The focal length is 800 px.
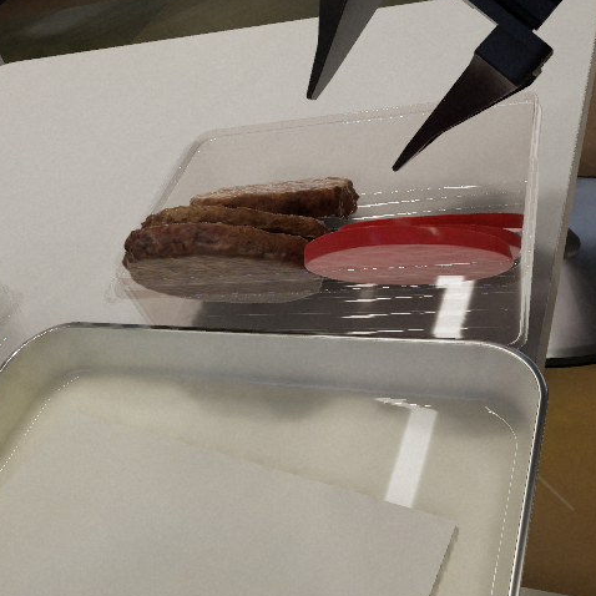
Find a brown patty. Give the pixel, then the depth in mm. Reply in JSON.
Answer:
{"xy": [139, 259], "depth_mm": 343}

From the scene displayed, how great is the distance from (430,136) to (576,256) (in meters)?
1.257

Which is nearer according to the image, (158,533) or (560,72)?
(158,533)

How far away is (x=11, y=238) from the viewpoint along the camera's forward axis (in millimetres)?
543

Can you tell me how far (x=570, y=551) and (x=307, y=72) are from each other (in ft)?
2.777

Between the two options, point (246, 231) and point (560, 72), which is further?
point (560, 72)

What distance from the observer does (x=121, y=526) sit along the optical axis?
12.78 inches

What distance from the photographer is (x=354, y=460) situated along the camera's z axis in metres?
0.323

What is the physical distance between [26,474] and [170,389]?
0.248ft

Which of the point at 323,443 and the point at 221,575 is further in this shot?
the point at 323,443

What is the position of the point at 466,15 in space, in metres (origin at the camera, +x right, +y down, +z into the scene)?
(0.126, -0.212, 0.606)

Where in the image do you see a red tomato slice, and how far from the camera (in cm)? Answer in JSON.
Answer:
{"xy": [380, 241], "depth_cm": 29.5}

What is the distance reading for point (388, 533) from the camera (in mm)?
291

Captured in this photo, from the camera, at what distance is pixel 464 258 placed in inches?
12.29

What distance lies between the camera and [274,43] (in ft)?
2.195

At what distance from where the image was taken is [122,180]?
56.2 centimetres

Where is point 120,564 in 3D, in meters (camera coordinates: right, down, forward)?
(-0.070, 0.105, 0.311)

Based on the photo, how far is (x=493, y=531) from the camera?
28.4cm

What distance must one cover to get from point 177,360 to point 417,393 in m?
0.117
